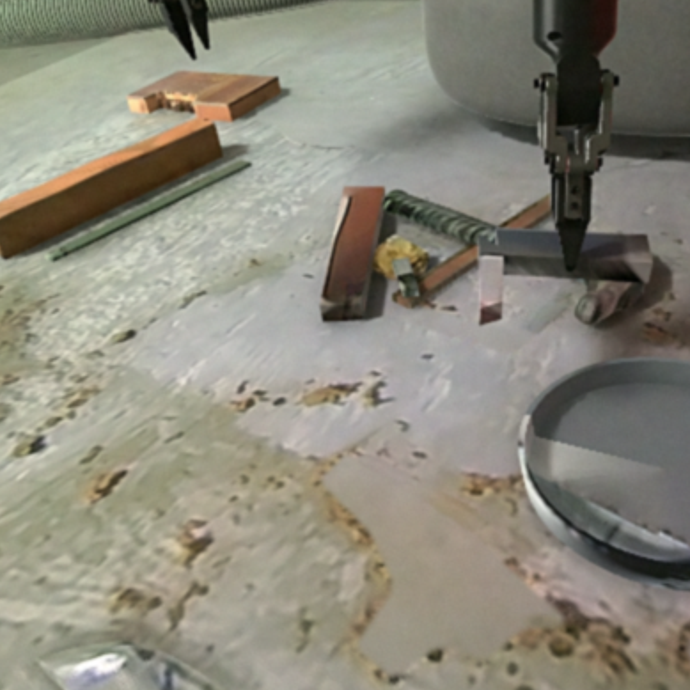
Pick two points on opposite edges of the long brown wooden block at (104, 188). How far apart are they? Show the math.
Real size: about 6.3 cm
Opposite edges: (92, 161), (114, 209)
Apparent size = sqrt((114 - 92)^2 + (209 - 161)^2) = 53 px
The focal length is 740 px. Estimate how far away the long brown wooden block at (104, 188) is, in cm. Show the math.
Distance from the camera = focal length * real size / apparent size = 740 * 6.3 / 53 = 88.0 cm
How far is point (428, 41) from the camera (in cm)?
87.9
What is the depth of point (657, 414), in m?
0.494
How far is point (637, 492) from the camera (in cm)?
44.5
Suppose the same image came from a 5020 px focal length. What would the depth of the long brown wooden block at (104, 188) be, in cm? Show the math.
Distance from the camera = focal length * real size / apparent size = 5020 * 6.3 / 53 = 596.7 cm
